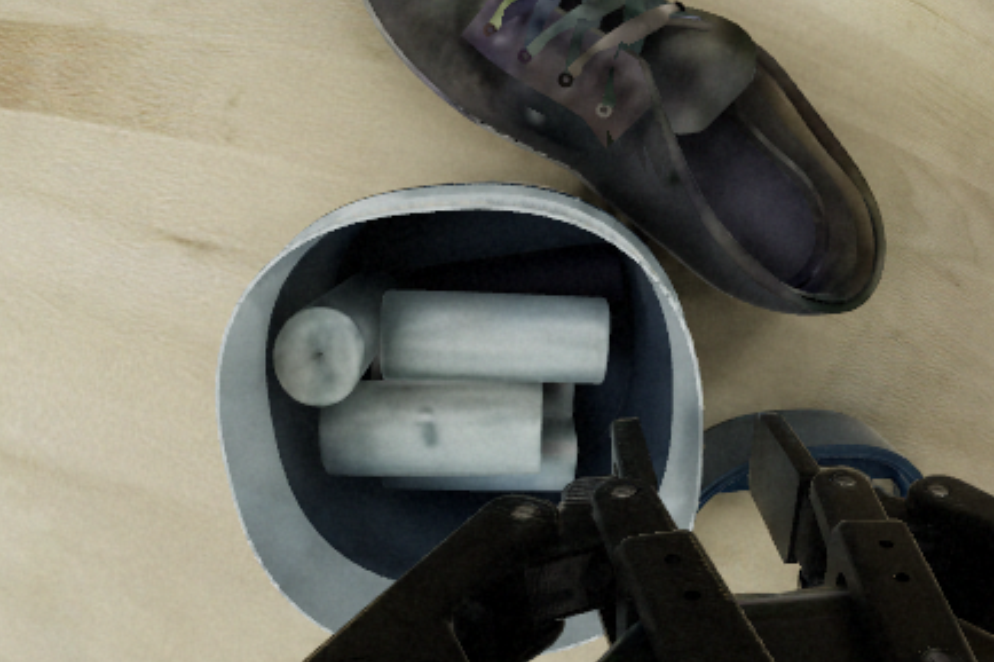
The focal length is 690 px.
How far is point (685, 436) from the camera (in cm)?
19.5
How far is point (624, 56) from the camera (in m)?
0.189
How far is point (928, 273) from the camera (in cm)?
29.7
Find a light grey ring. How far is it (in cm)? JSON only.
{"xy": [248, 466], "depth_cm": 18.0}
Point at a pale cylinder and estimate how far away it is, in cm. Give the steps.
Location: (385, 443)
Edges: (318, 428), (540, 428)
Span in pixels = 540 - 318 = 222 px
Real span ≈ 7.8 cm
Depth = focal length * real span / span in pixels = 690 * 7.8 / 222 = 24.2 cm
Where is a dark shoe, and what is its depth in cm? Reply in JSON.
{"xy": [486, 35], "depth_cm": 20.2}
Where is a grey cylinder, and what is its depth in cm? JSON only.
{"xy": [351, 331], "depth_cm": 19.7}
